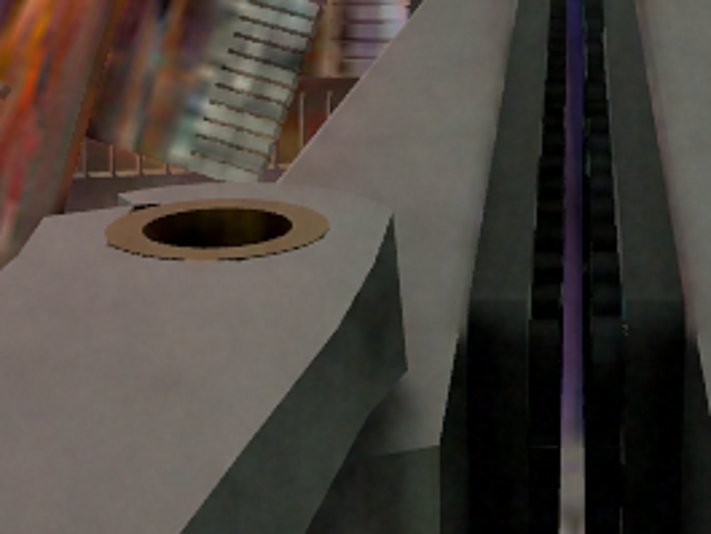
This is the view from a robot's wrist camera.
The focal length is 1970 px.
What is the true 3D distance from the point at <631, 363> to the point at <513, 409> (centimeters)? 0.4 cm
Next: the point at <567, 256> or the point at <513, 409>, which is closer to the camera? The point at <513, 409>
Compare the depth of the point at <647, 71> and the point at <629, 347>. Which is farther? The point at <647, 71>
